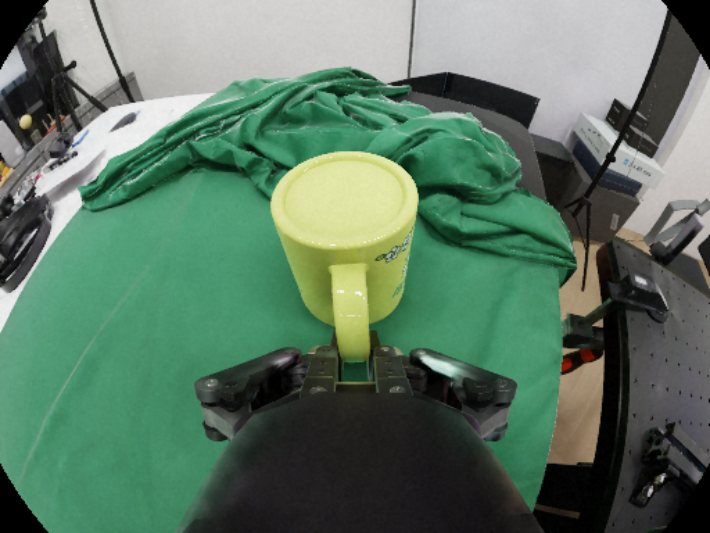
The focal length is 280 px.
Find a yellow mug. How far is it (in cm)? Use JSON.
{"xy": [344, 211], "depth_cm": 14.5}
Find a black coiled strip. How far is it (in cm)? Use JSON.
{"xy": [45, 225], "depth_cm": 30.8}
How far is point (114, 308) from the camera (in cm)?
21.2
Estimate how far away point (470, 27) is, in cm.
79.4
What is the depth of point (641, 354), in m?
0.145
